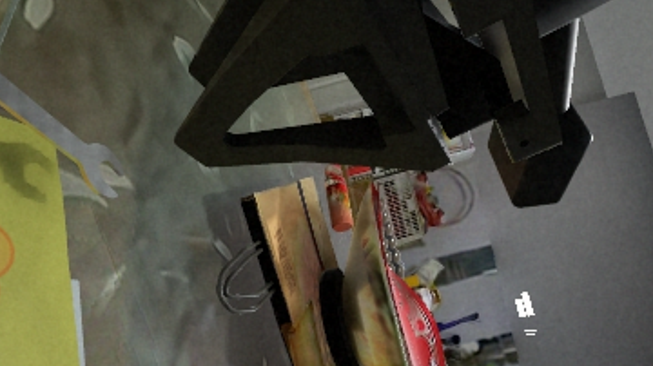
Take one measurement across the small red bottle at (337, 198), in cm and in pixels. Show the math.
Real span ≈ 10.4 cm
Edges: (334, 174), (343, 231)
Apparent span = √((343 − 334)² + (231 − 174)²) = 58 px
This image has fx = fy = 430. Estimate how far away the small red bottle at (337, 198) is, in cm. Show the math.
Distance from the camera = focal length × real span ÷ apparent span = 430 × 10.4 ÷ 58 = 77.1 cm
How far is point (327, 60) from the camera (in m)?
0.158
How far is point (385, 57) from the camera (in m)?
0.094
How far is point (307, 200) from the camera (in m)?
0.532
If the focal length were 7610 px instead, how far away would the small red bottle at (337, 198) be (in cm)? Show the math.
Distance from the camera = focal length × real span ÷ apparent span = 7610 × 10.4 ÷ 58 = 1364.6 cm
